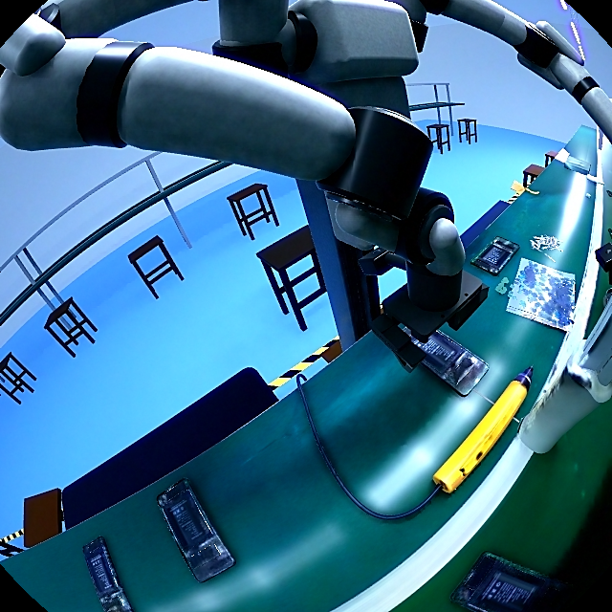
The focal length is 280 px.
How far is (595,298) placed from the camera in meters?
0.353

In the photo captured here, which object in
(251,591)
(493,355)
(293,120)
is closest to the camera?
(293,120)

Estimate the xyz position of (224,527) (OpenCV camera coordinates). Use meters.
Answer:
(-0.113, 0.307, 0.284)

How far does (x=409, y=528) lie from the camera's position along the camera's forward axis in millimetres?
238

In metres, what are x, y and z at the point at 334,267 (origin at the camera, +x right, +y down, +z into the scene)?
(0.066, -0.091, 0.640)

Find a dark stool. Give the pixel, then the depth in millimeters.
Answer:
(281, 251), 1366 millimeters

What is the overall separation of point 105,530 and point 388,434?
52.1 centimetres

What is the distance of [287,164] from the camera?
131 millimetres

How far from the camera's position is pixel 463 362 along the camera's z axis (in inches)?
14.76

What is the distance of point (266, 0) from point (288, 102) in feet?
0.765

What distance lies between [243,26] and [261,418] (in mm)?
533

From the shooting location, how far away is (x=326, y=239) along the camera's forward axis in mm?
594

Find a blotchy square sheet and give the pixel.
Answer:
[542,295]

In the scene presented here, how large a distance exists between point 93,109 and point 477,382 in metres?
0.488

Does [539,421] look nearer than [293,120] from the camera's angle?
No

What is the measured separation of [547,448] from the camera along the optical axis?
226mm

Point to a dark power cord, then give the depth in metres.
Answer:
(323,452), 0.339 metres

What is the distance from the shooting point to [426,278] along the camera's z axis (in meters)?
0.228

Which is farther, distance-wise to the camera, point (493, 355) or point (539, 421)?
point (493, 355)

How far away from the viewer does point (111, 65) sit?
2.68 inches
